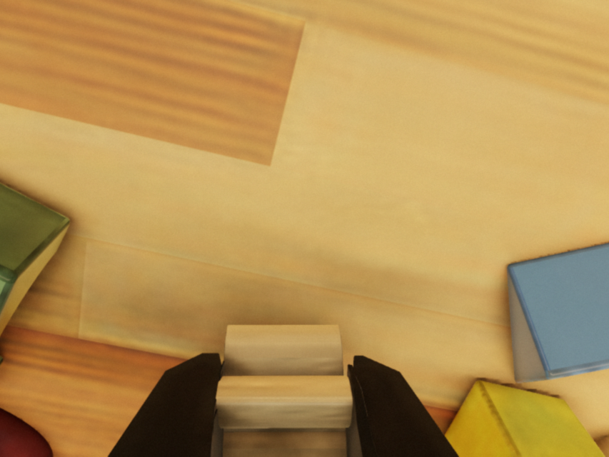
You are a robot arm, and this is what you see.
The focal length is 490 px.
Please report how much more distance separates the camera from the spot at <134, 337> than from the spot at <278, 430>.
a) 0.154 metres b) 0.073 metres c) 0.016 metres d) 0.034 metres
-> d
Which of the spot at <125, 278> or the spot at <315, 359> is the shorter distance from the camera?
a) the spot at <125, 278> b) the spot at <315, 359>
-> b
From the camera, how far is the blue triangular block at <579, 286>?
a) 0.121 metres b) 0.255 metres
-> a
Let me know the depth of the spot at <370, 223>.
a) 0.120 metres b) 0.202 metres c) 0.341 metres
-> a
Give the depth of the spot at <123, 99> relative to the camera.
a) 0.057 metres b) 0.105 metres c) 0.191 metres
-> b
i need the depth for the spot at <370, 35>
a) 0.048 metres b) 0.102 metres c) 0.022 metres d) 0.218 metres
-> b
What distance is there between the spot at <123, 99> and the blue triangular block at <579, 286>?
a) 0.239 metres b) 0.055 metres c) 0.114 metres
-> c
